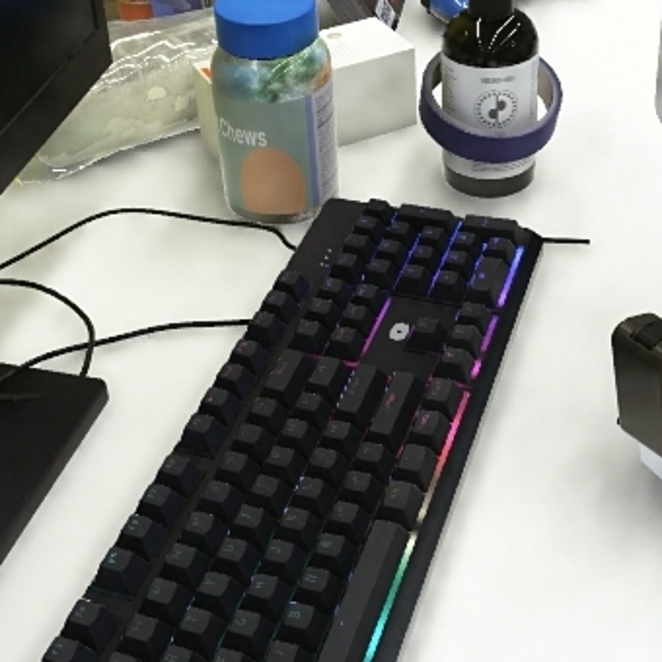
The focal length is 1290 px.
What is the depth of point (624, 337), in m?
0.483
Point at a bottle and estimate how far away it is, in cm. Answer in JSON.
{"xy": [474, 92], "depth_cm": 76.3}
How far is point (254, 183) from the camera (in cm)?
77.6
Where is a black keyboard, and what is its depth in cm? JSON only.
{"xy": [304, 569], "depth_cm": 53.9}
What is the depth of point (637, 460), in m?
0.609
